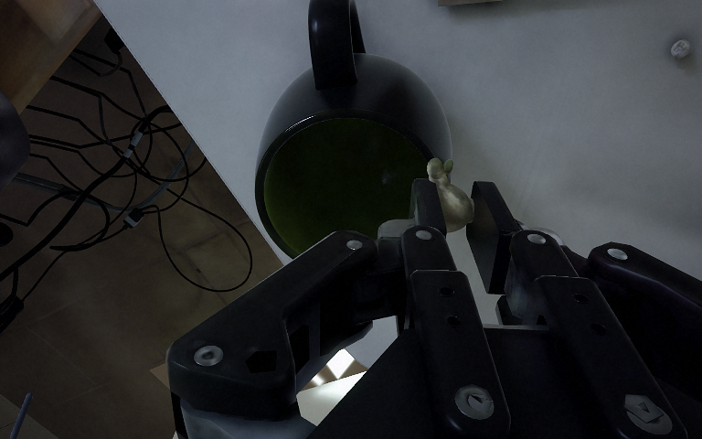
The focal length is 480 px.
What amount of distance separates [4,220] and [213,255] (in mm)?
577

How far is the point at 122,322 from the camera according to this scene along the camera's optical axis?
1.466 meters

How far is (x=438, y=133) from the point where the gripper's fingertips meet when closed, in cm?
6.1

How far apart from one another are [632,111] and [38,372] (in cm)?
189.2

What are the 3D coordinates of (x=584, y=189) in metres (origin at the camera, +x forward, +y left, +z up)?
(0.327, -0.160, 0.020)

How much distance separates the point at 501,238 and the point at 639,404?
0.210 feet

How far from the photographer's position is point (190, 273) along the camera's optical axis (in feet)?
4.432

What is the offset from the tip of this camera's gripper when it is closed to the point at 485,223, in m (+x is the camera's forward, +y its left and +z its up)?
(-0.022, -0.007, -0.007)

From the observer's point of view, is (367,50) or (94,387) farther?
(94,387)

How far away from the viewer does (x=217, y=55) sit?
0.981 feet

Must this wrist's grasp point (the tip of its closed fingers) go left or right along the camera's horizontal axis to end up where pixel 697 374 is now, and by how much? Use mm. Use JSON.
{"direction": "right", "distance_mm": 46}

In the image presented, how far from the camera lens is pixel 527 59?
0.941ft

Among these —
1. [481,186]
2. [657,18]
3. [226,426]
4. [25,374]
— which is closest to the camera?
[226,426]

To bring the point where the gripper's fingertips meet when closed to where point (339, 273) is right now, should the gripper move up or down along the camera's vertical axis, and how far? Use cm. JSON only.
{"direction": "down", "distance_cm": 1.8}

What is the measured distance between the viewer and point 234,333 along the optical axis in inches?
3.56

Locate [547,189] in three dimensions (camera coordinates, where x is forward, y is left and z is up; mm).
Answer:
(329, -135, 20)

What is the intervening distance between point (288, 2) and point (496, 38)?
0.125 meters

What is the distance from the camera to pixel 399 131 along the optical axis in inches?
7.88

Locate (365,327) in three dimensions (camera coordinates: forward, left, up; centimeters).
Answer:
(12.7, -0.4, -2.9)

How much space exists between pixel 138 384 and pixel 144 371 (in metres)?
0.074

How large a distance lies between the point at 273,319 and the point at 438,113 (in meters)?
0.168

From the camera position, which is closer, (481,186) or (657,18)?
(481,186)

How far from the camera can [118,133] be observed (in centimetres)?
114.8

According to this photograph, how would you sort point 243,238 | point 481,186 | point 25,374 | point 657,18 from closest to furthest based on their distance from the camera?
1. point 481,186
2. point 657,18
3. point 243,238
4. point 25,374

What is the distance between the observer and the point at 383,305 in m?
0.124

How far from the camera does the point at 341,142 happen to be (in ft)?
1.025

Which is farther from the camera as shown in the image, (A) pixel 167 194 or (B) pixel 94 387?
(B) pixel 94 387
